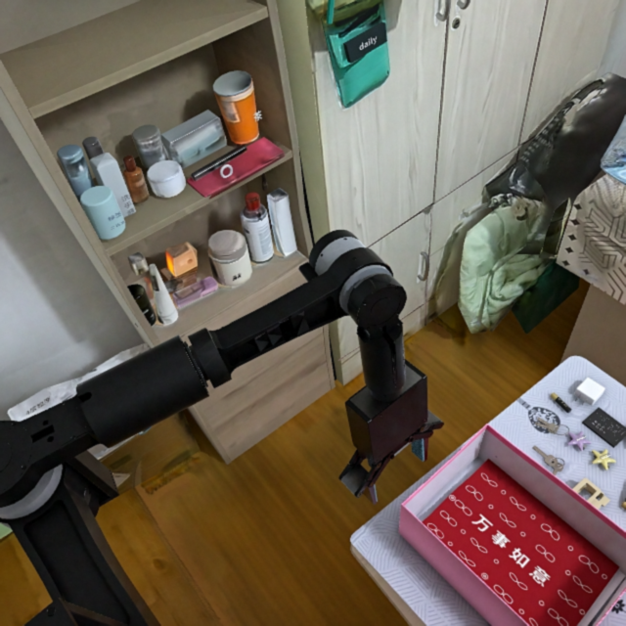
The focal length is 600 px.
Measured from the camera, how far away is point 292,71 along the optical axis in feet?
3.919

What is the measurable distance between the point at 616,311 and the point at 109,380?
150.1 centimetres

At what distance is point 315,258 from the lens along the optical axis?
62.4 cm

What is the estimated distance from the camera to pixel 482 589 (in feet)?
2.686

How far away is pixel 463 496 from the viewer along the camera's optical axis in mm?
976

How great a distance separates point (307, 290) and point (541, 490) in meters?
0.586

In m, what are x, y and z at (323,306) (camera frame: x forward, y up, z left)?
(0.599, 0.006, -0.010)

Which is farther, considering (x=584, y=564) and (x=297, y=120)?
(x=297, y=120)

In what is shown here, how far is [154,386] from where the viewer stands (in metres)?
0.538

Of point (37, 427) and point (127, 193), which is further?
point (127, 193)

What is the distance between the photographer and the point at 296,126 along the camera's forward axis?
1.301 m

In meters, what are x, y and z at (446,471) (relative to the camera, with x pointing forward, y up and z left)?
(0.952, -0.253, -0.212)

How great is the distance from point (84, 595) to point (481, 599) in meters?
0.568

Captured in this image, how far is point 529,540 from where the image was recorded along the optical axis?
92.3 centimetres

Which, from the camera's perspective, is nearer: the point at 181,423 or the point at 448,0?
the point at 448,0

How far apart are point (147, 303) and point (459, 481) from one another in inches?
30.84

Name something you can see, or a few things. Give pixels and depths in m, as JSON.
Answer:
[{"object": "pink box", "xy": [508, 462], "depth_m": 0.970}, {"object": "thin black rectangular slab", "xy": [602, 428], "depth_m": 1.051}, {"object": "white charger", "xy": [594, 388], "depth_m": 1.088}]

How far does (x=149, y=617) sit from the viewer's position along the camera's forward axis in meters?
0.507
